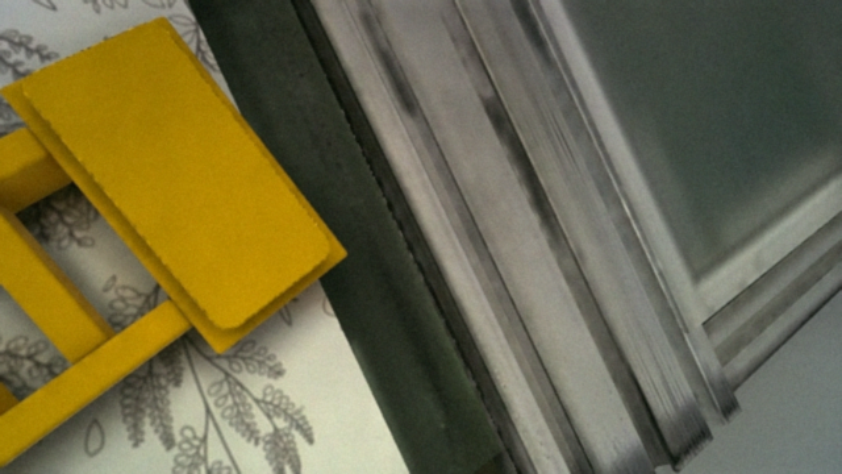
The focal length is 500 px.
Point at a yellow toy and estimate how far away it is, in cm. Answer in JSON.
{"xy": [155, 94], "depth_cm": 9.9}
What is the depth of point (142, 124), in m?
0.097
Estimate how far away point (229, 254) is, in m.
0.100
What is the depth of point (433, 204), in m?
0.155
